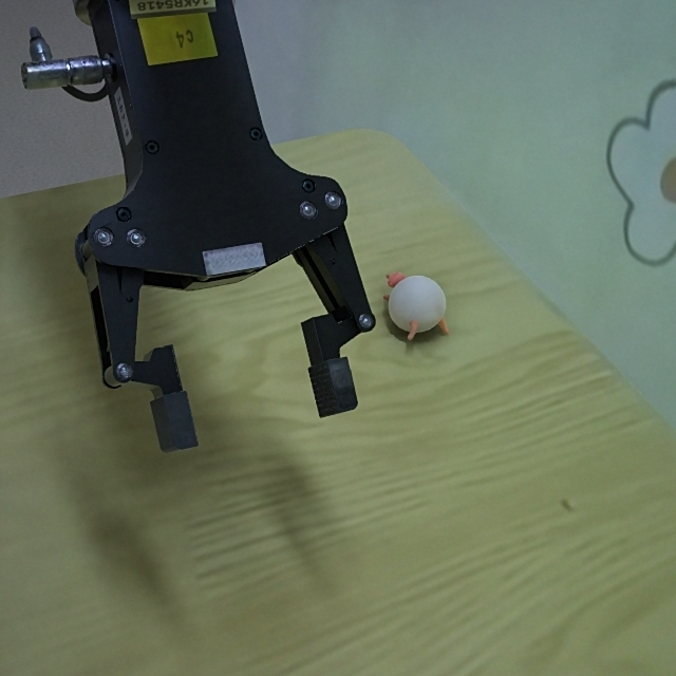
Depth estimate for the spot at pixel [425, 641], please.
A: 181 mm
B: 281 mm
C: 676 mm
D: 436 mm
D
Order the white round animal figurine at [428, 301] and the spot at pixel [409, 650] by distance to the camera: which is closest?
A: the white round animal figurine at [428, 301]
B: the spot at pixel [409, 650]
B
the depth at the spot at pixel [181, 318]?
A: 546 mm
B: 1128 mm
C: 265 mm
D: 2329 mm
A
Estimate the camera's range to the spot at pixel [12, 583].
A: 238 mm
B: 429 mm
B
